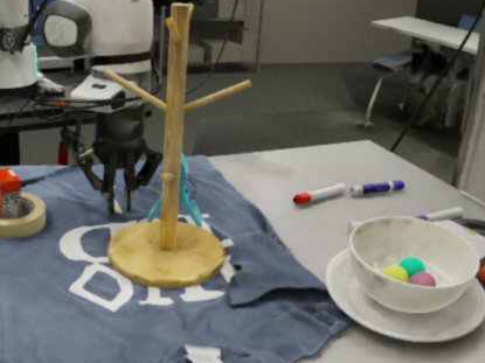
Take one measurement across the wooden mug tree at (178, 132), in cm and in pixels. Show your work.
Physical span ≈ 35.7 cm
Endpoints: (176, 3), (181, 288)
Apparent span = sqrt((181 - 176)^2 + (288 - 3)^2) = 285 px
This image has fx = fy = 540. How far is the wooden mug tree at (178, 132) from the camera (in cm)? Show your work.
Depth = focal length * physical span / apparent span = 540 * 35.7 / 285 = 67.6 cm
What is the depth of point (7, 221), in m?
0.745
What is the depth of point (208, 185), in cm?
96.6
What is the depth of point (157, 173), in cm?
100.7
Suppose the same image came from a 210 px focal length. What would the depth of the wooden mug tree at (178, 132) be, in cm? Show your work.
Depth = focal length * physical span / apparent span = 210 * 35.7 / 285 = 26.3 cm
